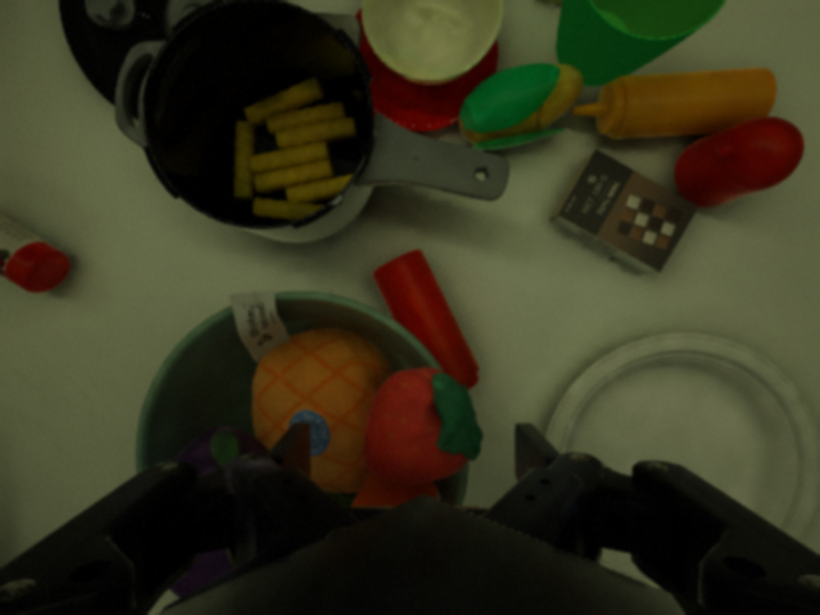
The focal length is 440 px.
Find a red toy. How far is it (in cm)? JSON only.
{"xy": [750, 143], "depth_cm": 23.9}
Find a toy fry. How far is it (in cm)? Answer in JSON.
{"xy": [303, 95], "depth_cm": 28.3}
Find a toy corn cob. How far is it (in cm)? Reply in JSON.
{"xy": [534, 98], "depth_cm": 25.5}
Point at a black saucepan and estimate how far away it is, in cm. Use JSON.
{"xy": [199, 64], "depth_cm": 24.2}
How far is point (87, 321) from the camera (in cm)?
31.0
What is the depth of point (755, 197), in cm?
29.6
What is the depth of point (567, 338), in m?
0.30
